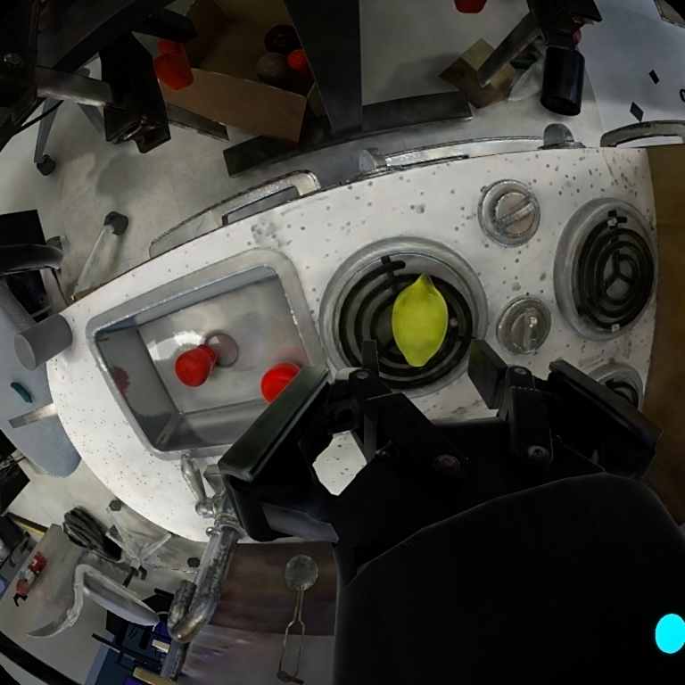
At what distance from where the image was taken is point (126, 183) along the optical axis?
2.333 feet

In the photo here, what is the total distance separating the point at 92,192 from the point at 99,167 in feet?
0.269

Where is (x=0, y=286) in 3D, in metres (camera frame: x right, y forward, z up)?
(-0.696, 0.386, 0.113)

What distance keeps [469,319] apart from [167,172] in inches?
33.93

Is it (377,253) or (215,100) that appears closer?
(377,253)

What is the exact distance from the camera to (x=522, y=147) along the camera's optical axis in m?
0.293

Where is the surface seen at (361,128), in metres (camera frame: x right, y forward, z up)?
(0.042, 0.597, 0.463)

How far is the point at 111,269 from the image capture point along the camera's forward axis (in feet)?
2.675

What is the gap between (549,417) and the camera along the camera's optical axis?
115 mm

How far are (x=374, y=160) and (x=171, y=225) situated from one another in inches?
29.24

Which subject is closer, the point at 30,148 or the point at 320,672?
the point at 320,672

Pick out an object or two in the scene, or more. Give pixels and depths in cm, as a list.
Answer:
- tap lever (189,476): 29.1 cm
- yellow green lemon toy (409,308): 20.0 cm
- faucet (210,591): 19.3 cm
- grey cylinder (50,339): 24.1 cm
- round grey utensil (299,572): 27.8 cm
- red toy (197,360): 30.7 cm

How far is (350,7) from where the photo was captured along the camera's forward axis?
176 mm

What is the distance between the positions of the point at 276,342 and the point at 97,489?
177.1 centimetres

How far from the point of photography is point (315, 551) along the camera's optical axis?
360 millimetres

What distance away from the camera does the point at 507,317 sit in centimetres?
23.9

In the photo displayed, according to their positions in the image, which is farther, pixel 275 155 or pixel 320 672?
pixel 275 155

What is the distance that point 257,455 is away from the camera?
0.076 meters
